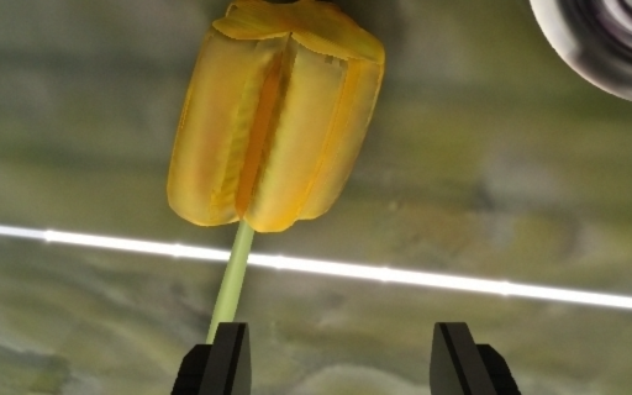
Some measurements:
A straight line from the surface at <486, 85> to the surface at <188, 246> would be 136 millimetres long.
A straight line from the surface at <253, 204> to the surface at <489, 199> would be 91 millimetres long.
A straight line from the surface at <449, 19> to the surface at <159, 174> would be 123 millimetres long.
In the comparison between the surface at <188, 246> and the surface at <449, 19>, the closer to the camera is the surface at <449, 19>.
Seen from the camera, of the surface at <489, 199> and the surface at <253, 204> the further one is the surface at <489, 199>.
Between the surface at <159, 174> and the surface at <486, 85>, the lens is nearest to the surface at <486, 85>.
